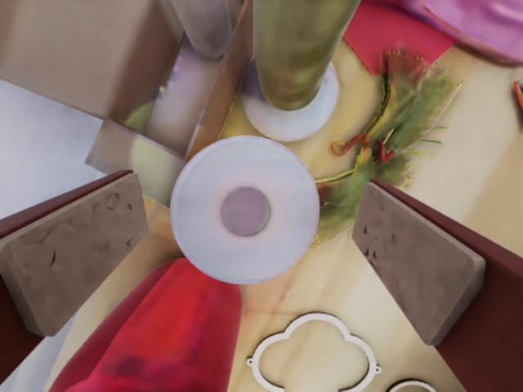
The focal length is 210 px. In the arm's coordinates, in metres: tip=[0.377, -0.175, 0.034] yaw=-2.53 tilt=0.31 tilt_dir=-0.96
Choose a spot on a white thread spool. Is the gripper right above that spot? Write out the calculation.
White thread spool: at (215, 216)
Where the gripper would land: (252, 203)
Gap right in the picture ≈ -0.015 m
Gap up in the picture ≈ -0.005 m
Picture right, in the arm's axes = (cos(yaw), sin(yaw)) = (cos(-2.53), sin(-2.53)) = (-0.819, -0.574)
Picture up, in the arm's axes = (-sin(yaw), cos(yaw)) = (0.574, -0.819)
Move = gap right * picture right + gap up * picture up = -0.015 * (-0.819, -0.574) + (-0.005) * (0.574, -0.819) = (0.009, 0.013) m
Target = tip + move = (0.377, -0.175) + (0.009, 0.013) = (0.386, -0.162) m
Length of the move = sqrt(0.009^2 + 0.013^2) = 0.016 m
Lined up (within 0.02 m)? 0.016 < 0.02, so yes
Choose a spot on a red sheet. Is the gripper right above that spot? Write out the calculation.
Red sheet: at (382, 19)
Where the gripper would land: (252, 203)
Gap right in the picture ≈ 0.079 m
Gap up in the picture ≈ 0.117 m
Picture right, in the arm's axes = (cos(yaw), sin(yaw)) = (cos(-2.53), sin(-2.53)) = (-0.819, -0.574)
Picture up, in the arm's axes = (-sin(yaw), cos(yaw)) = (0.574, -0.819)
Move = gap right * picture right + gap up * picture up = 0.079 * (-0.819, -0.574) + 0.117 * (0.574, -0.819) = (0.002, -0.141) m
Target = tip + move = (0.377, -0.175) + (0.002, -0.141) = (0.379, -0.316) m
Length of the move = sqrt(0.002^2 + (-0.141)^2) = 0.141 m
Lined up (within 0.02 m)? 0.141 >= 0.02, so no
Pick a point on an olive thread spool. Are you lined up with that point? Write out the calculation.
Olive thread spool: at (288, 88)
Where the gripper would land: (252, 203)
Gap right in the picture ≈ 0.015 m
Gap up in the picture ≈ 0.053 m
Picture right, in the arm's axes = (cos(yaw), sin(yaw)) = (cos(-2.53), sin(-2.53)) = (-0.819, -0.574)
Picture up, in the arm's axes = (-sin(yaw), cos(yaw)) = (0.574, -0.819)
Move = gap right * picture right + gap up * picture up = 0.015 * (-0.819, -0.574) + 0.053 * (0.574, -0.819) = (0.018, -0.052) m
Target = tip + move = (0.377, -0.175) + (0.018, -0.052) = (0.395, -0.227) m
Length of the move = sqrt(0.018^2 + (-0.052)^2) = 0.055 m
Lined up (within 0.02 m)? 0.055 >= 0.02, so no
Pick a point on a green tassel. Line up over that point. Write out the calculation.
Green tassel: at (412, 110)
Where the gripper would land: (252, 203)
Gap right in the picture ≈ 0.103 m
Gap up in the picture ≈ 0.058 m
Picture right, in the arm's axes = (cos(yaw), sin(yaw)) = (cos(-2.53), sin(-2.53)) = (-0.819, -0.574)
Picture up, in the arm's axes = (-sin(yaw), cos(yaw)) = (0.574, -0.819)
Move = gap right * picture right + gap up * picture up = 0.103 * (-0.819, -0.574) + 0.058 * (0.574, -0.819) = (-0.051, -0.107) m
Target = tip + move = (0.377, -0.175) + (-0.051, -0.107) = (0.326, -0.282) m
Length of the move = sqrt((-0.051)^2 + (-0.107)^2) = 0.119 m
Already lined up (within 0.02 m)? 0.119 >= 0.02, so no
